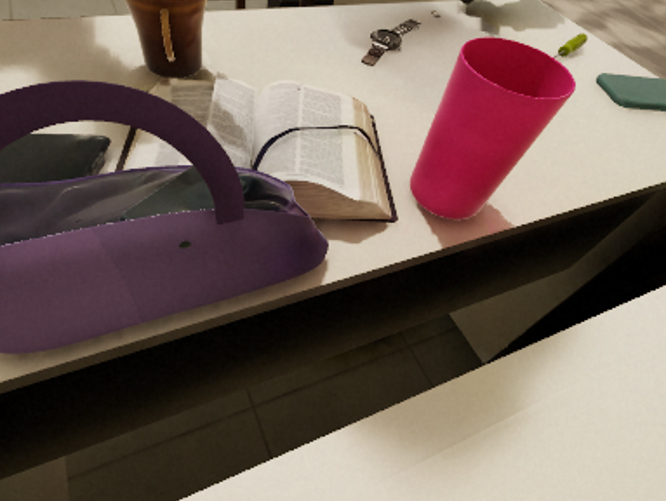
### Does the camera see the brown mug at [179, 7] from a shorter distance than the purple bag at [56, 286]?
no

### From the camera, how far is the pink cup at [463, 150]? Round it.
approx. 13 inches

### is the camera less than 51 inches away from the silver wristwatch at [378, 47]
yes

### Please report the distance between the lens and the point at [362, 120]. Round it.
approx. 17 inches

